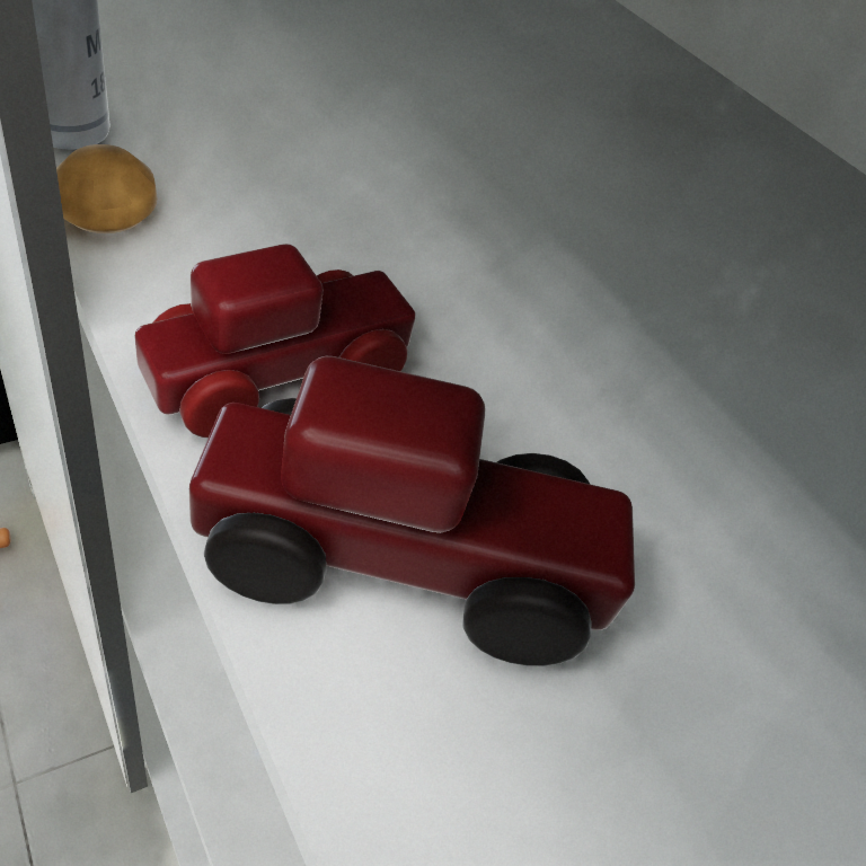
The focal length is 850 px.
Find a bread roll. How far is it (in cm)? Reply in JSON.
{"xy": [126, 185], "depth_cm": 45.8}
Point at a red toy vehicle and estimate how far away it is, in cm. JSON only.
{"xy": [564, 540], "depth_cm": 30.7}
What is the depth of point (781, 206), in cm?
57.0
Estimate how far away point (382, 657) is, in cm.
32.4
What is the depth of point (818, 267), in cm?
52.8
